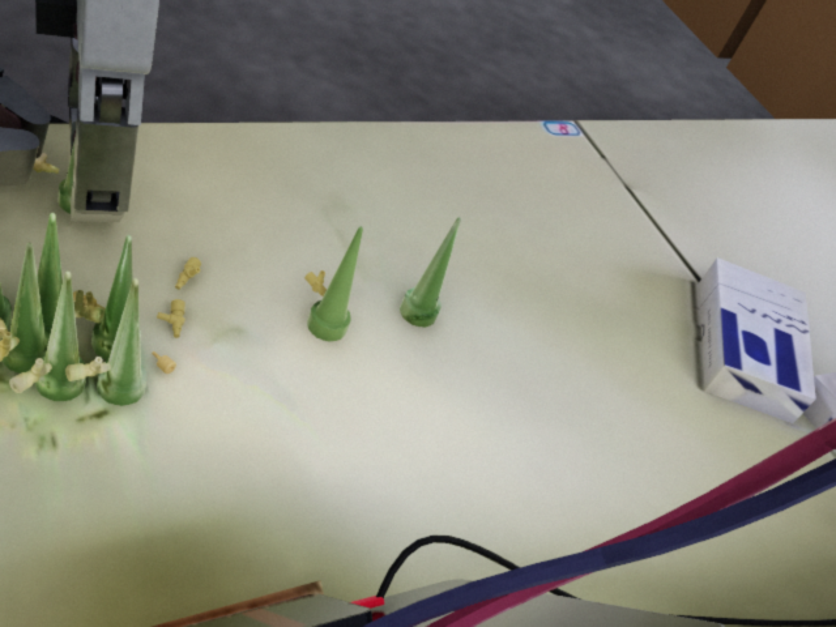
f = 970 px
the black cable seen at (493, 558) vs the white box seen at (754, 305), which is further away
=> white box
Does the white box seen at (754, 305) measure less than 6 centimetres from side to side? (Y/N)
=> N
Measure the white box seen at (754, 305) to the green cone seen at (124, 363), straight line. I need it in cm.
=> 53.2
